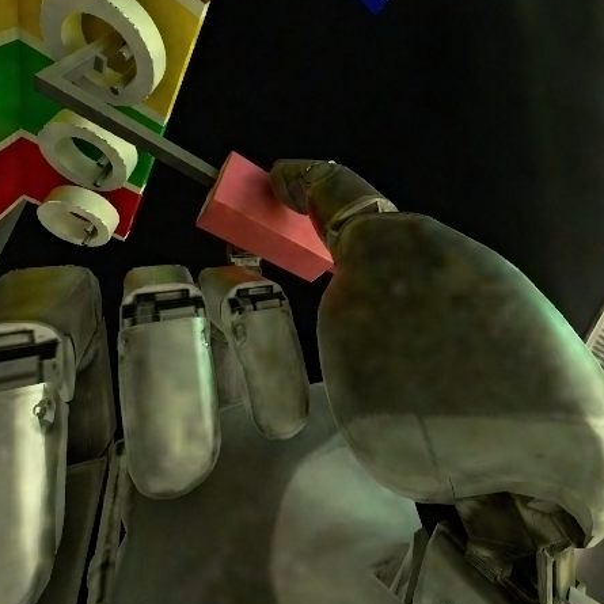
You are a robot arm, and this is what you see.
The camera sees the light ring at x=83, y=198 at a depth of 0.18m.
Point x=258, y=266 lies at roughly 0.14m from the camera.
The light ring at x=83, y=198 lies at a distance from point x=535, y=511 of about 0.23m.
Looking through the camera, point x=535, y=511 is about 0.04m away.
